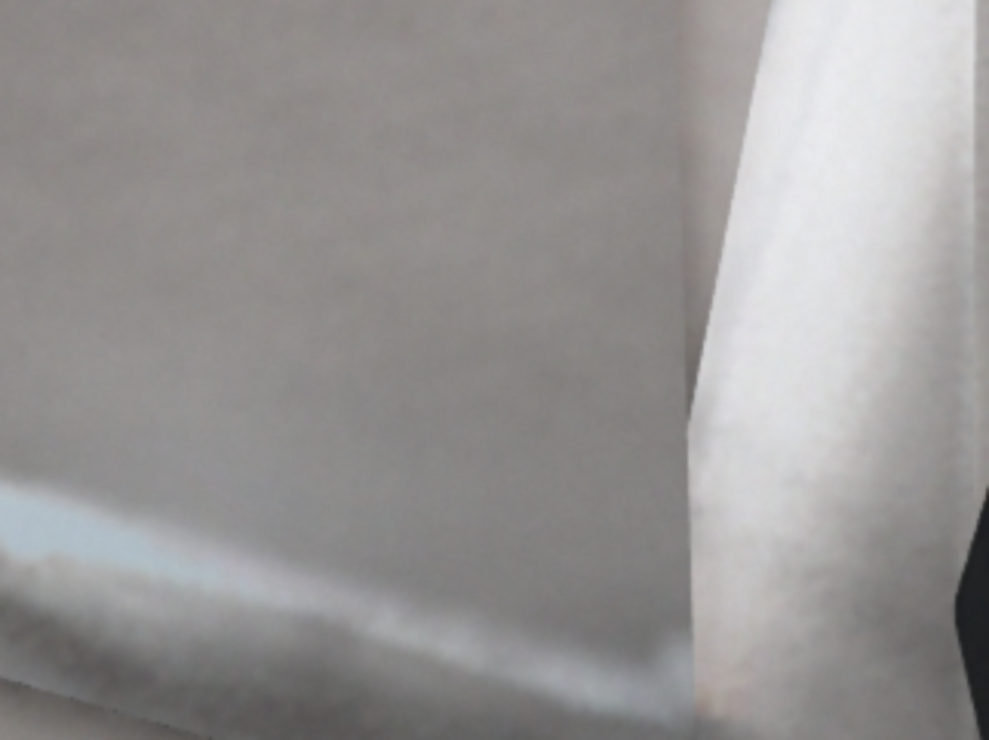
The forward offset of the beige panel seen at 158,302 from the gripper's fingertips along the gripper's pointing direction is 4 cm.
The forward offset of the point at 468,508 from the gripper's fingertips along the gripper's pointing direction is 2 cm.
Aligning the TCP with the beige panel seen at 158,302 requires a shift to the left.
I need to move sideways to line up with the point at 468,508, and the move is 1 cm to the right.
